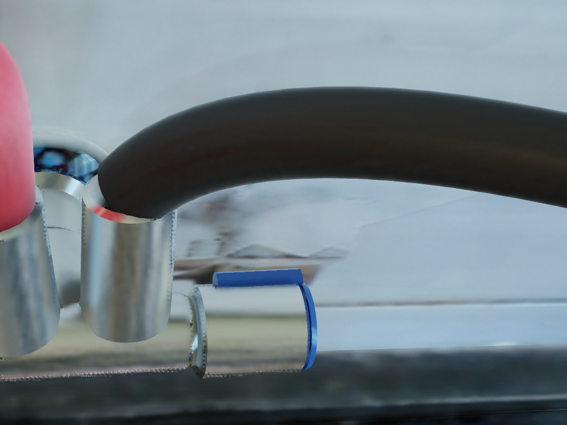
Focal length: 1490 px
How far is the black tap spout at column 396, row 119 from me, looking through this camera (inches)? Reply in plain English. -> 12.6 inches, roughly.
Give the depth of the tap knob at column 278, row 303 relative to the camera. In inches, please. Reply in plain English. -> Close to 15.2 inches.
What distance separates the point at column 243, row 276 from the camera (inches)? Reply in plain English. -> It's about 15.3 inches away.
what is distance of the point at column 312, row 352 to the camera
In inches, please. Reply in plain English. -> 15.2 inches.
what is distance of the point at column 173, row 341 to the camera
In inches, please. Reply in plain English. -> It's about 14.9 inches away.
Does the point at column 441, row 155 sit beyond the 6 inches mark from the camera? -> Yes.
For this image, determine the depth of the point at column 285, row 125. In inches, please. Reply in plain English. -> 12.9 inches, roughly.
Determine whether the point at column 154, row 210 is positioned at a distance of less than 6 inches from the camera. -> No.
